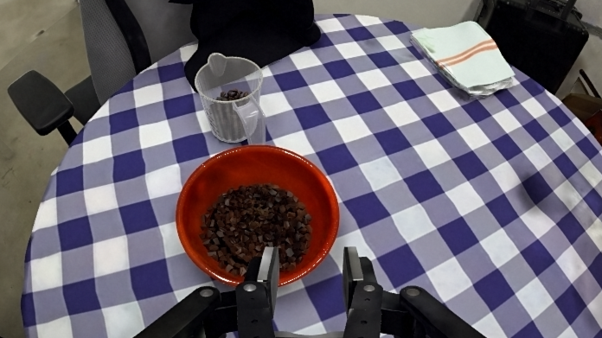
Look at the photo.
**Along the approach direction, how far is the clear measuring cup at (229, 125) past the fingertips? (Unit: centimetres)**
Roughly 25.7cm ahead of the tips.

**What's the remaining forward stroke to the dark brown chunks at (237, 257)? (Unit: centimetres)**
Still 15.3cm.

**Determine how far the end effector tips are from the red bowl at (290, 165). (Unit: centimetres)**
Distance is 22.0cm.

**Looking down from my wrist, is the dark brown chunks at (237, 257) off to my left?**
Yes.

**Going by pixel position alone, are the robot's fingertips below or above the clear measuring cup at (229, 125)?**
The robot's fingertips appear below the clear measuring cup at (229, 125) in the image.

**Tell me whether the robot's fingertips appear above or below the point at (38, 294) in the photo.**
The robot's fingertips appear above the point at (38, 294) in the photo.

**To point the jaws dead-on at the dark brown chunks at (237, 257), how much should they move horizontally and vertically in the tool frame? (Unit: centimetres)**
It's 7.6cm left and 8.6cm down in the gripper's frame.

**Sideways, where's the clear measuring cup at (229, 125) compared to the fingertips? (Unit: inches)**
About 3.9in left.

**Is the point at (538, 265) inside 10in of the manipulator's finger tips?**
No.

